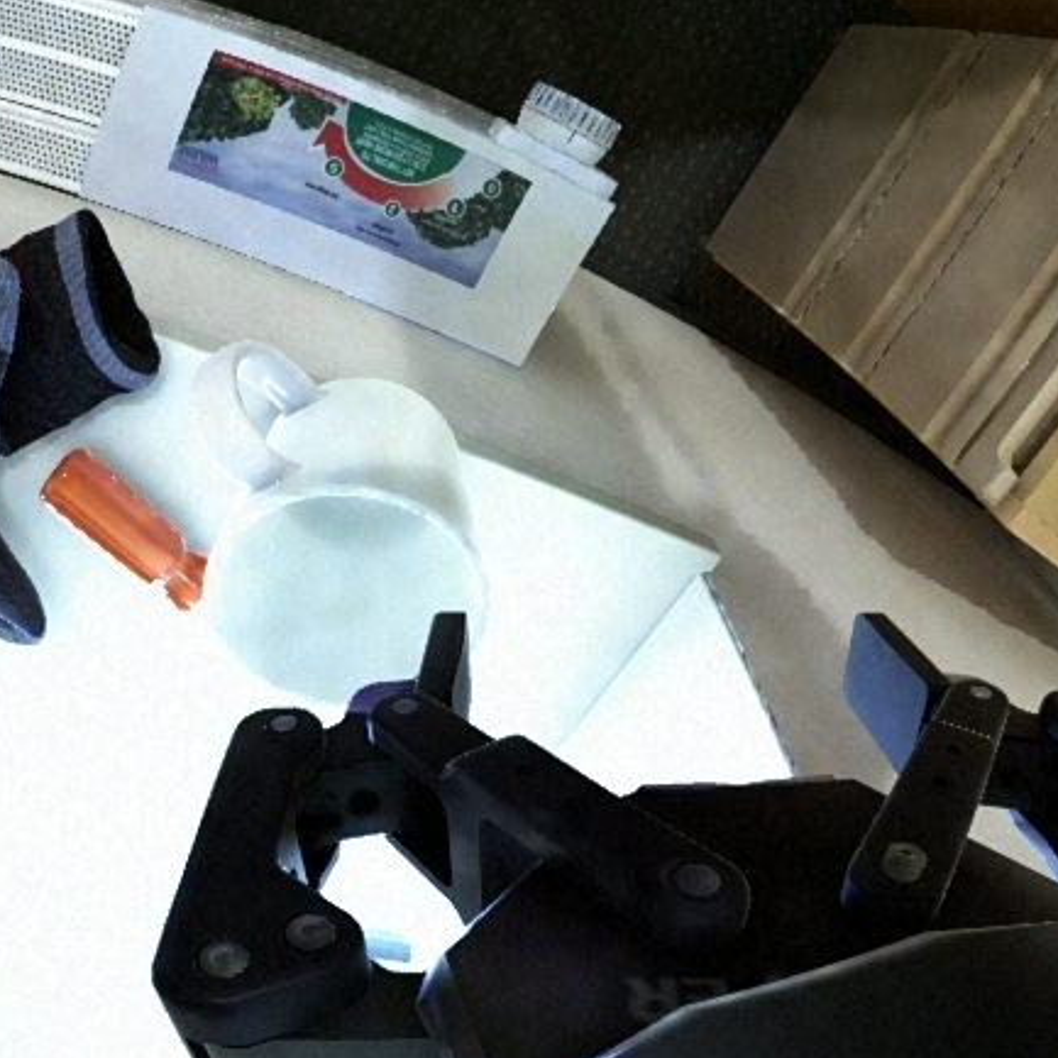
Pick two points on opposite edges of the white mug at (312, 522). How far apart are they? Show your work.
True size ≈ 7.7 cm
Edges: (222, 529), (471, 510)
Size in the image = √((471 − 222)² + (529 − 510)²) = 250 px
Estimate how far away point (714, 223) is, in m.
0.99
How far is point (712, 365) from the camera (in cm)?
83.1
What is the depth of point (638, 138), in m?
0.90
